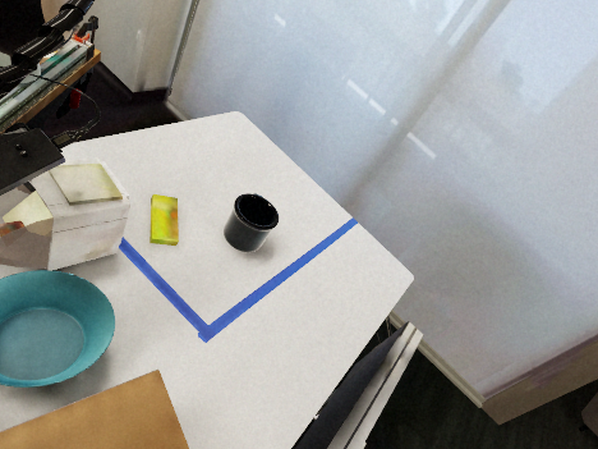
<question>How far are the blue bowl @ (x=24, y=322) and the dark mug @ (x=256, y=210) from each other? (in inches)</question>
<answer>19.1</answer>
<question>Give me the range from the camera to the white box @ (x=50, y=243). (in inches)</question>
<answer>25.9</answer>
<question>How far from the camera would you say the dark mug @ (x=256, y=210) is? (in inches)</question>
<answer>37.8</answer>
<question>Checking: how far is the yellow block @ (x=168, y=224) from the white box @ (x=50, y=243)? (in inches)</question>
<answer>9.5</answer>
<question>Range to the surface at (x=44, y=137)? (in inches)</question>
<answer>17.0</answer>
<question>I want to know how far the yellow block @ (x=168, y=224) is from the camera. (in inches)</question>
<answer>34.3</answer>
